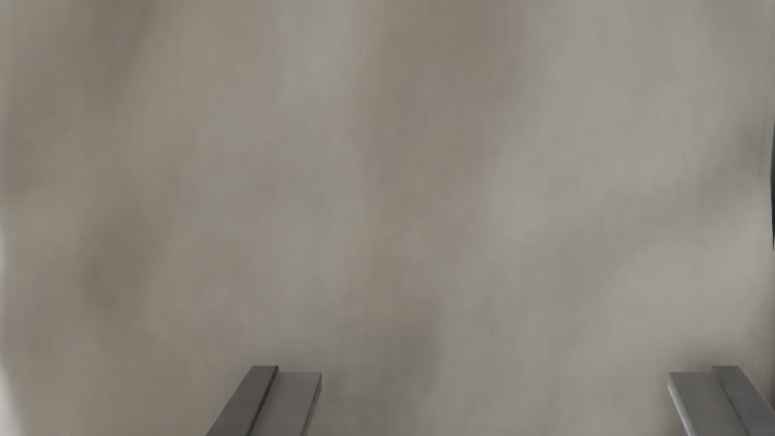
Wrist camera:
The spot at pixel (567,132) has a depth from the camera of 18 cm.
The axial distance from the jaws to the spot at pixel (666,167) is 3 cm.
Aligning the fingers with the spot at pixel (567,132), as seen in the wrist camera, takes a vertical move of 4 cm up.
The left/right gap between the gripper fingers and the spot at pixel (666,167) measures 4 cm to the right.
